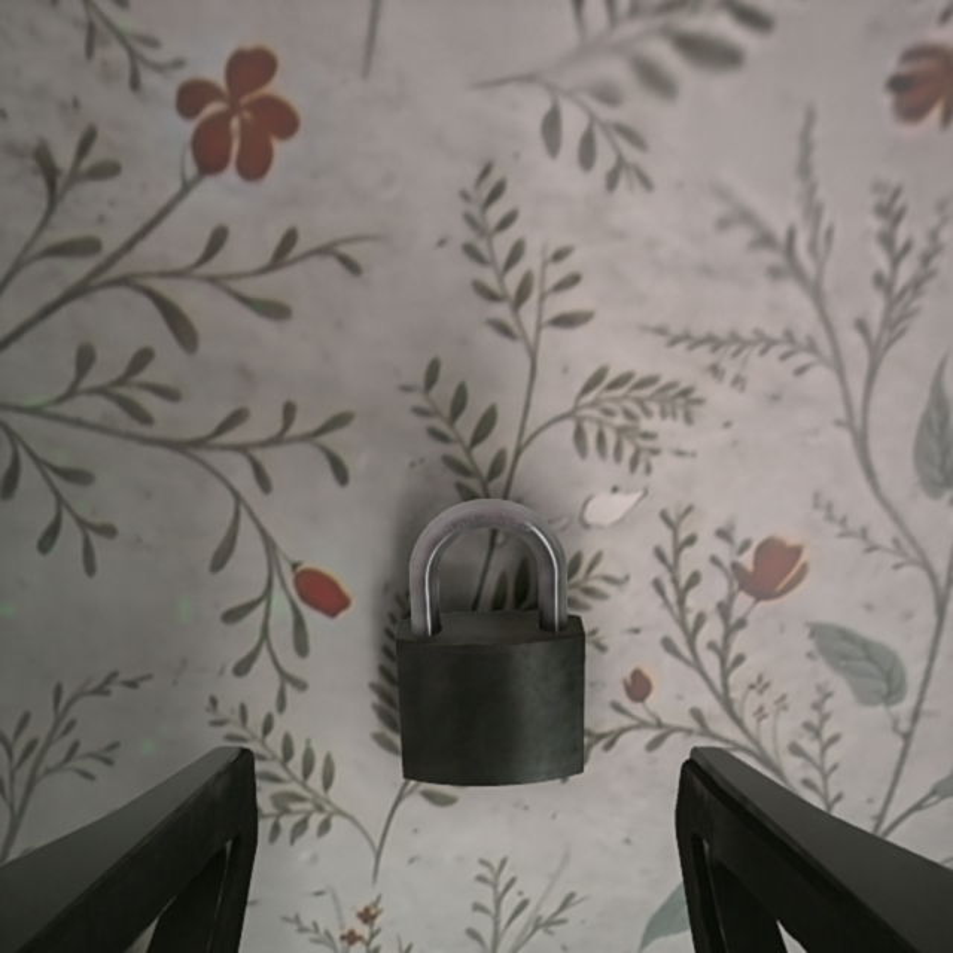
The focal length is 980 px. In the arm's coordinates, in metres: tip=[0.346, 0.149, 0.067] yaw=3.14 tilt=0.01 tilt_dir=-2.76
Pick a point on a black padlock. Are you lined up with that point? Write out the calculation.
Black padlock: at (463, 679)
Where the gripper would land: (468, 702)
Offset right in the image: about -0.001 m
Offset up in the image: about 0.004 m
Image right, in the arm's axes = (cos(yaw), sin(yaw)) = (cos(3.14), sin(3.14)) = (-1.000, 0.002)
Image up, in the arm's axes = (-sin(yaw), cos(yaw)) = (-0.002, -1.000)
Move = offset right * image right + offset up * image up = -0.001 * (-1.000, 0.002) + 0.004 * (-0.002, -1.000) = (0.001, -0.004) m
Target = tip + move = (0.346, 0.149) + (0.001, -0.004) = (0.347, 0.145) m
Distance to move = sqrt(0.001^2 + (-0.004)^2) = 0.004 m
Lined up (within 0.02 m)? 0.004 < 0.02, so yes
